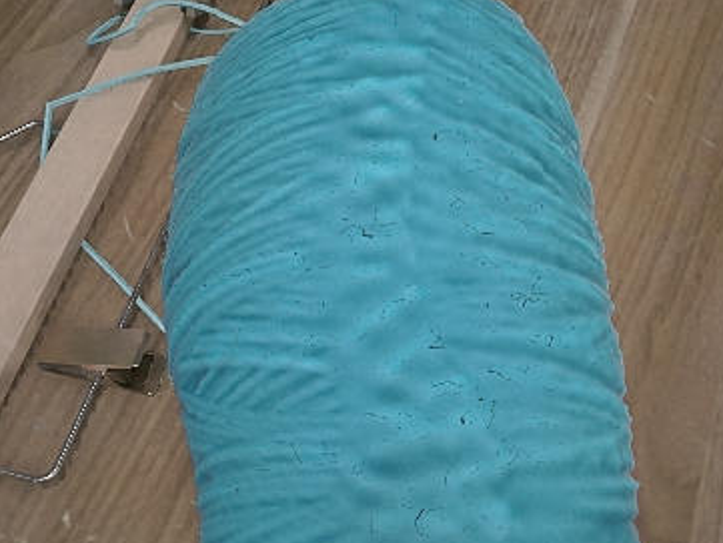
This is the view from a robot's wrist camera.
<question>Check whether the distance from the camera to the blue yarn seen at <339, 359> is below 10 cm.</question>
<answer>No</answer>
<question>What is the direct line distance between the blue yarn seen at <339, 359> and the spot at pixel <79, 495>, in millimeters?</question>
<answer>Just about 188 mm.</answer>
